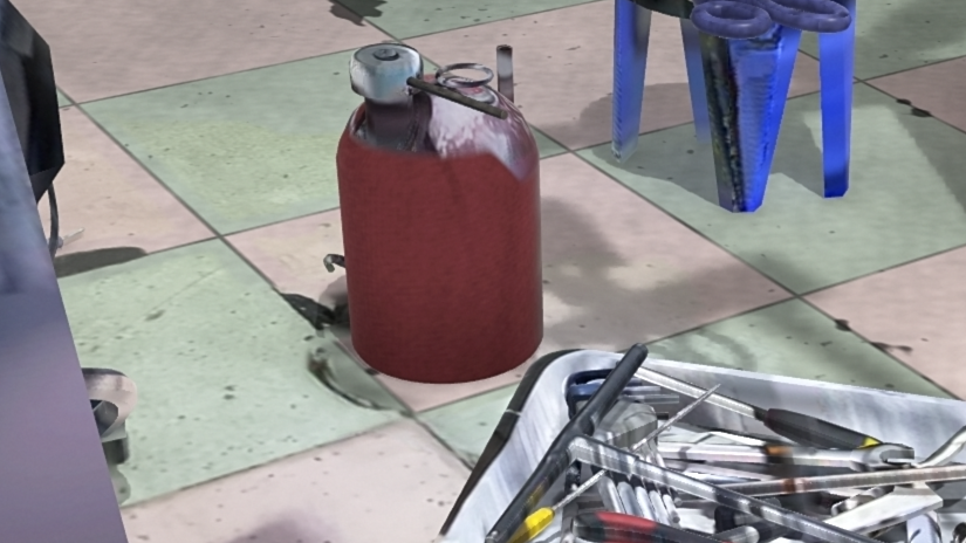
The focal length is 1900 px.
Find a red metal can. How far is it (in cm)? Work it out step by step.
Location: (471, 276)
Opposite edges: (340, 217), (540, 212)
Size in pixels = √((540 − 340)² + (217 − 212)²) = 200 px
Physical size ≈ 12.1 cm
Depth = focal length × physical size / size in pixels = 1900 × 12.1 / 200 = 115.0 cm
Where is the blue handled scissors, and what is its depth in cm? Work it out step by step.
Location: (713, 14)
Opposite edges: (694, 6), (849, 25)
Size in pixels = √((849 − 694)² + (25 − 6)²) = 156 px
Physical size ≈ 8.4 cm
Depth = focal length × physical size / size in pixels = 1900 × 8.4 / 156 = 102.3 cm
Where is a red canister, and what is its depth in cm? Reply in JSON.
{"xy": [369, 63], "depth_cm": 108.4}
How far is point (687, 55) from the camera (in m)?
1.479
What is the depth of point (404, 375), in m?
1.183
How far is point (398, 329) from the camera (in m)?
1.166
